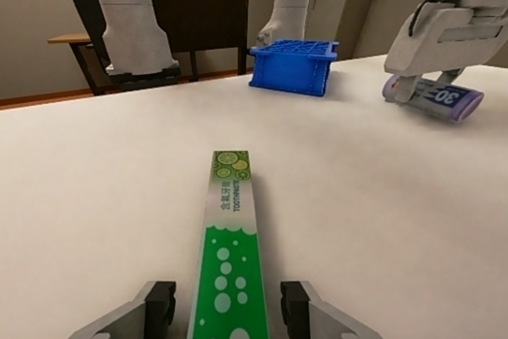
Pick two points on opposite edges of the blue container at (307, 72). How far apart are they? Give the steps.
Real size ≈ 15.0 cm
Opposite edges: (254, 64), (330, 69)
Size in pixels = √((330 - 254)² + (69 - 64)²) = 76 px
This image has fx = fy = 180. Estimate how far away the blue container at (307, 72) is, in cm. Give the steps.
Depth = focal length × real size / size in pixels = 180 × 15.0 / 76 = 35.5 cm
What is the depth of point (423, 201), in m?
0.16
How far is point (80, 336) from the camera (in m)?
0.06
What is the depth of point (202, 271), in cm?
9.2
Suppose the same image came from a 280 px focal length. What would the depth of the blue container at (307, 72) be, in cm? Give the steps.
Depth = focal length × real size / size in pixels = 280 × 15.0 / 76 = 55.3 cm
